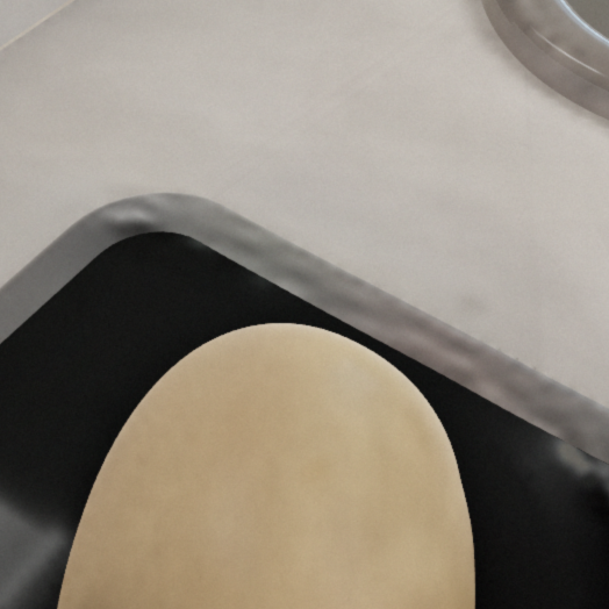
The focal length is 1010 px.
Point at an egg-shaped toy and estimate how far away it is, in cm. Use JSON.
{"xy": [206, 604], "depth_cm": 6.7}
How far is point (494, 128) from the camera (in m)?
0.153
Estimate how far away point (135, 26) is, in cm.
16.1
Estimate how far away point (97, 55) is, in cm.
15.5
